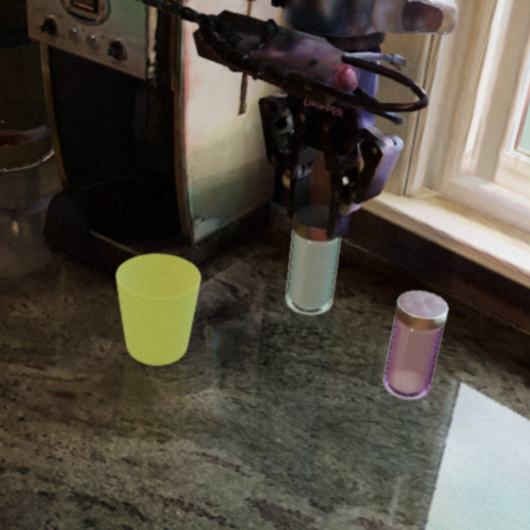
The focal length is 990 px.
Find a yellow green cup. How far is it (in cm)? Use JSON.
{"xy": [150, 335], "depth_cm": 88.8}
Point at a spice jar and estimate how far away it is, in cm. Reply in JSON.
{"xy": [418, 348], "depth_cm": 86.8}
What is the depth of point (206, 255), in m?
1.07
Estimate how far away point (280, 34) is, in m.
0.73
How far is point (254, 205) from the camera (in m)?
1.11
